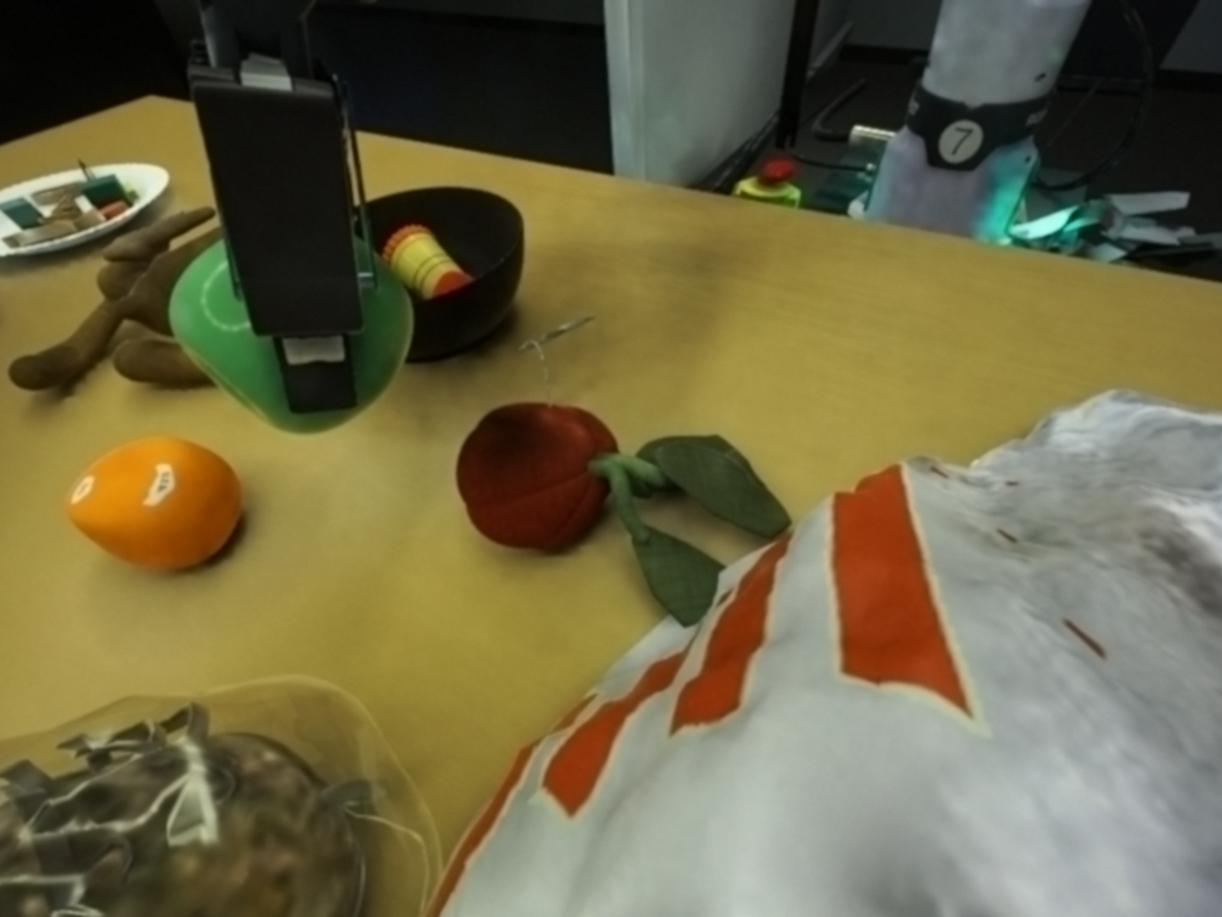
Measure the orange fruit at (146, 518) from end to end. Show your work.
Actual size ≈ 6.7 cm
Edges: (125, 561), (186, 440)
Size in the image = √((186 − 125)² + (561 − 440)²) = 136 px
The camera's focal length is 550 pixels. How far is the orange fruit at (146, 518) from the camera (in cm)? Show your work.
Distance from the camera = focal length × actual size / size in the image = 550 × 6.7 / 136 = 27.1 cm
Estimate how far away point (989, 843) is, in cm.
11.7
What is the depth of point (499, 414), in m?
0.28
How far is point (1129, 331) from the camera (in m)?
0.39
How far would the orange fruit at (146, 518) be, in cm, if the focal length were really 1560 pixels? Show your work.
Distance from the camera = focal length × actual size / size in the image = 1560 × 6.7 / 136 = 76.9 cm
